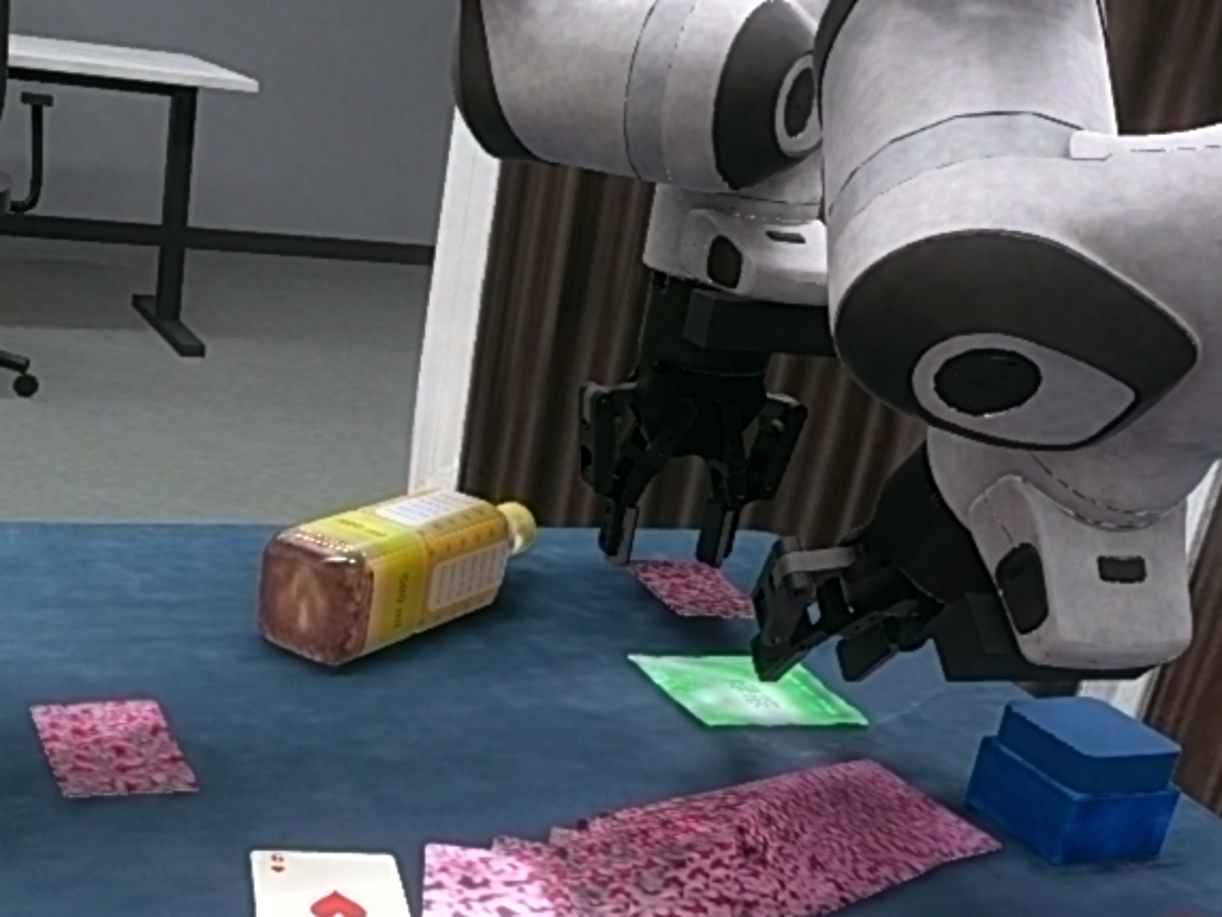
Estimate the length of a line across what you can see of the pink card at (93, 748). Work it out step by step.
Real size ≈ 5.6 cm
Edge pixels: (47, 751), (177, 744)
Apparent size = √((177 - 47)² + (751 - 744)²) = 130 px
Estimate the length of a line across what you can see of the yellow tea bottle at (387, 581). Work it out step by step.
Real size ≈ 7.5 cm
Edge pixels: (365, 506), (404, 638)
Apparent size = √((404 - 365)² + (638 - 506)²) = 138 px
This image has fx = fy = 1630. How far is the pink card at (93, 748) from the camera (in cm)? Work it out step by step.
Distance = focal length · real size / apparent size = 1630 · 5.6 / 130 = 70.2 cm
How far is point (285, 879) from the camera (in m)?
0.618
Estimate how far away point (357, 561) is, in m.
0.793
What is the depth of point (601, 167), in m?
0.817
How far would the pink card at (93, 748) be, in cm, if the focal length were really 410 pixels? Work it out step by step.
Distance = focal length · real size / apparent size = 410 · 5.6 / 130 = 17.7 cm
